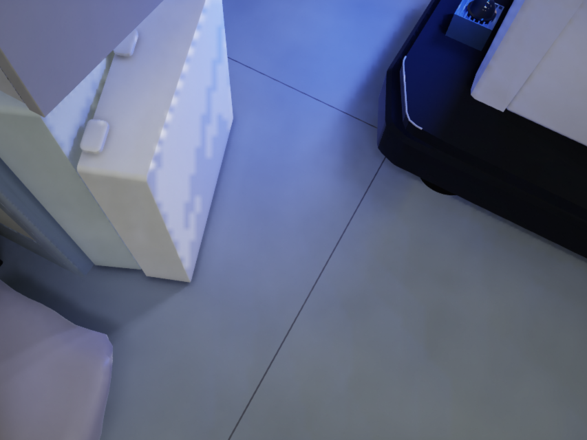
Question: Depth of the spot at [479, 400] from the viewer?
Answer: Approximately 74 centimeters

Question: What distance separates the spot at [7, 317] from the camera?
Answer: Approximately 65 centimeters

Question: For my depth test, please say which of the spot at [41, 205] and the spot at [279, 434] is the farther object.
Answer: The spot at [279, 434]

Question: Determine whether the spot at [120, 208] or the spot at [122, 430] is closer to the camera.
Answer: The spot at [120, 208]

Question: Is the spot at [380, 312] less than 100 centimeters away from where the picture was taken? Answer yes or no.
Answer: Yes

